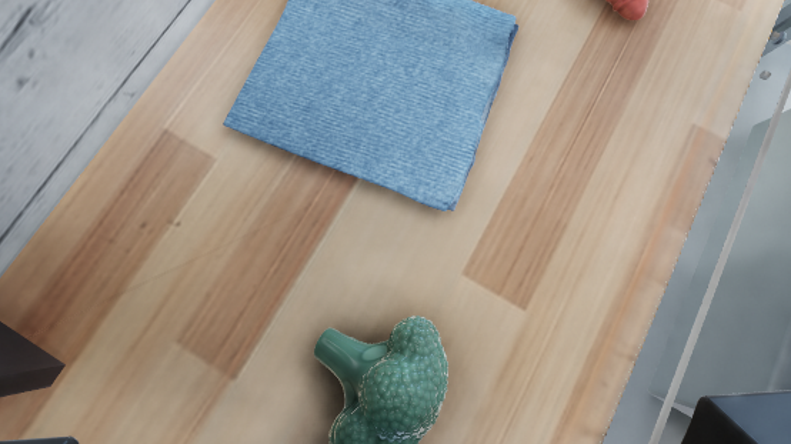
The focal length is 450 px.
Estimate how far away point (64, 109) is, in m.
0.177
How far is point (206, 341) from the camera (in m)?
0.187
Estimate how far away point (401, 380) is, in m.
0.151
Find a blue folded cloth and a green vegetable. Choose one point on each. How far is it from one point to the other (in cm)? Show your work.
Blue folded cloth: pixel (394, 54), depth ≈ 21.2 cm
Green vegetable: pixel (381, 373), depth ≈ 15.6 cm
Gap in the image plane ≈ 12.6 cm
Depth gap = 21.2 - 15.6 = 5.6 cm
Distance = sqrt(gap in the image plane^2 + depth gap^2) = sqrt(12.6^2 + 5.6^2) = 13.8 cm
